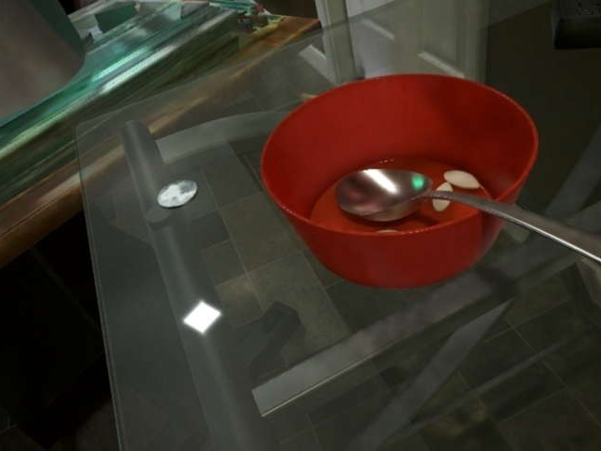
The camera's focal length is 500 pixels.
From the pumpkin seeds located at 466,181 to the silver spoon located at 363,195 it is 0.053 m.
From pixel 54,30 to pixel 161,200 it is 0.222 m.
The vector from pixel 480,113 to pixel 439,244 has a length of 0.093 m.
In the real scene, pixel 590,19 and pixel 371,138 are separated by 0.172 m, point to point.
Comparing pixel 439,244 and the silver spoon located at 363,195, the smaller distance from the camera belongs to pixel 439,244.
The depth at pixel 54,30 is 0.419 m.
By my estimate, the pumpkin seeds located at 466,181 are 0.250 m from the camera.
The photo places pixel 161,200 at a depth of 0.302 m.
